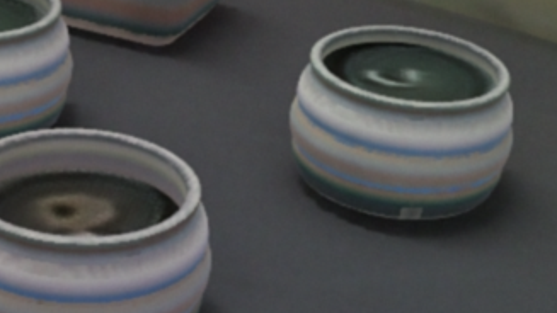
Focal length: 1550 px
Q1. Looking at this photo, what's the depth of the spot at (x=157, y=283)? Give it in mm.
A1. 345

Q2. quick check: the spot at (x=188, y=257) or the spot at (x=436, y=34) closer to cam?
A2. spot at (x=188, y=257)

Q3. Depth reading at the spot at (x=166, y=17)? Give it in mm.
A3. 520

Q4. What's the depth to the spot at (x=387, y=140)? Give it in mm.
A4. 420

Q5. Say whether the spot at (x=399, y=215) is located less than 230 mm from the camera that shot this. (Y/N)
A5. N.

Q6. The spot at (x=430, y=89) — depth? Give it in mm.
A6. 440

